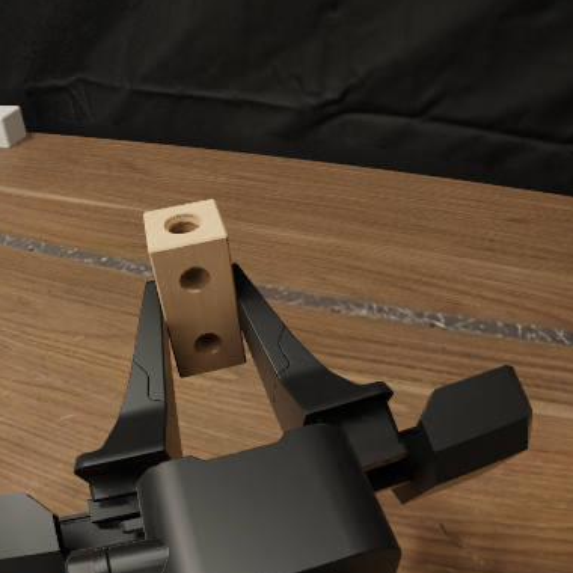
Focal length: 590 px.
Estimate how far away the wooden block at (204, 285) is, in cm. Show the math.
Physical span ≈ 2.6 cm
Endpoints: (158, 296), (233, 279)
Span in the image = √((233 - 158)² + (296 - 279)²) = 77 px
Depth = focal length · physical span / span in the image = 590 · 2.6 / 77 = 19.9 cm
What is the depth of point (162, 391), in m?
0.178
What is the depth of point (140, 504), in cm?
10.8
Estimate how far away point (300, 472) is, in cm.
10.9
